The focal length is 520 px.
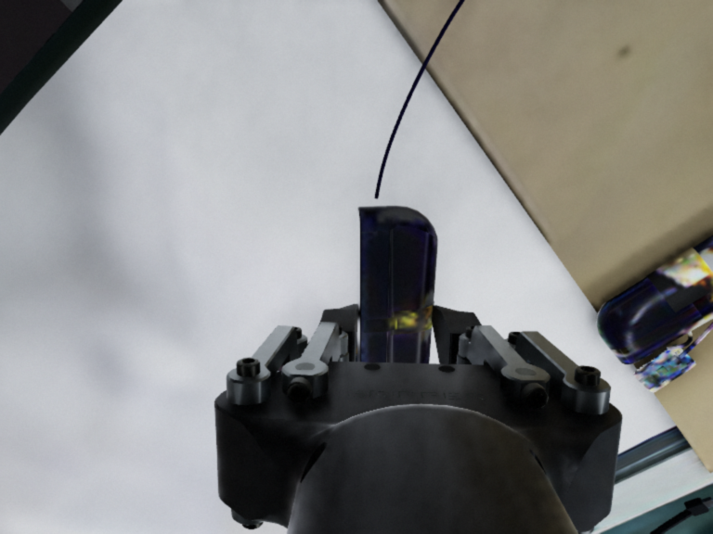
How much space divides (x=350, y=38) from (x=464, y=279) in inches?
5.48

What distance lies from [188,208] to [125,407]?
0.153m

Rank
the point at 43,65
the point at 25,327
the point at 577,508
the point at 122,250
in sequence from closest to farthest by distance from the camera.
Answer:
the point at 577,508 → the point at 43,65 → the point at 122,250 → the point at 25,327

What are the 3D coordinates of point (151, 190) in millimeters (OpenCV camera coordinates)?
(-108, -40, 276)

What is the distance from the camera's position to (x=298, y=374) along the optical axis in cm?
12.0

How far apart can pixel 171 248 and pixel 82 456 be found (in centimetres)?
18.4

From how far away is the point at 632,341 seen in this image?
0.285 meters

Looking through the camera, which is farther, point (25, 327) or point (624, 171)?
point (25, 327)

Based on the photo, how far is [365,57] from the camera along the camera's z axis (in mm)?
243

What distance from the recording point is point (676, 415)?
32.2cm

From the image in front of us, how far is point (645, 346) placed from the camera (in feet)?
0.937

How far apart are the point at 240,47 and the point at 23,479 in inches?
13.56

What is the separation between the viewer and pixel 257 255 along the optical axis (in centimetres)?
29.1

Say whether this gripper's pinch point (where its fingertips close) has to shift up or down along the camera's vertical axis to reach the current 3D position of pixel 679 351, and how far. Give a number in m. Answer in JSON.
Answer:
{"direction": "down", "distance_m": 0.029}

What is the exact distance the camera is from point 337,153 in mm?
264

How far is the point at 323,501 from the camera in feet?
0.251

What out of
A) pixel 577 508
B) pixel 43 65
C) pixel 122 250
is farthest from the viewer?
pixel 122 250

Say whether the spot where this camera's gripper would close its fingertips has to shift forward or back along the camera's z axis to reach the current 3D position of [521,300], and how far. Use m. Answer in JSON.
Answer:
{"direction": "forward", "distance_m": 0.062}

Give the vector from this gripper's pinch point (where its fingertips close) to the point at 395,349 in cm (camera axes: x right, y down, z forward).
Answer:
(0.0, 1.8, 0.0)

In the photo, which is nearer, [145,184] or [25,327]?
[145,184]

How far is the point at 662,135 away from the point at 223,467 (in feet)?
0.807

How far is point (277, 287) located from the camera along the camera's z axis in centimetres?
30.0

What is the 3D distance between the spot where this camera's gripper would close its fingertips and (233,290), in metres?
0.110

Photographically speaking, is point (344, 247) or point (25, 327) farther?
point (25, 327)

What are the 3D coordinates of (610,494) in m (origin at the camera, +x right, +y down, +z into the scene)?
(0.057, 0.051, 0.118)

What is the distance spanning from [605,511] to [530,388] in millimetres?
33

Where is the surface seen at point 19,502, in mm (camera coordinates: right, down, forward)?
(-251, 176, 389)
